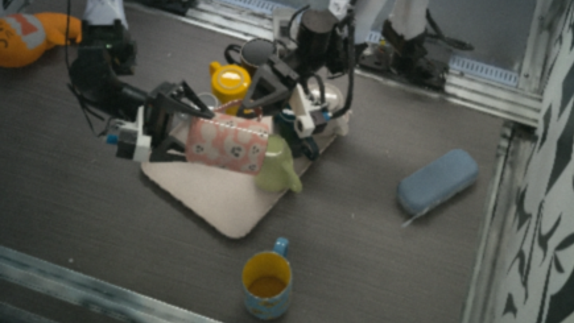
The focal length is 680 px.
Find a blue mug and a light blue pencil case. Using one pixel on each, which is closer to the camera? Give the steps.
Blue mug: at (271, 286), depth ≈ 123.6 cm
Light blue pencil case: at (462, 166), depth ≈ 136.1 cm
Depths: 123.6 < 136.1
Closer to the camera: blue mug
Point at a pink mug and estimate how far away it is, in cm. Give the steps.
Location: (211, 148)
Edge pixels: (190, 125), (267, 141)
Span in pixels = √((267 − 190)² + (141 − 125)²) = 79 px
True span ≈ 12.2 cm
Distance from the camera = focal length × true span / span in pixels = 680 × 12.2 / 79 = 105.0 cm
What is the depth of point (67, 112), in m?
1.411
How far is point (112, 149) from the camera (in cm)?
137.4
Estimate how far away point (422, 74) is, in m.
1.502
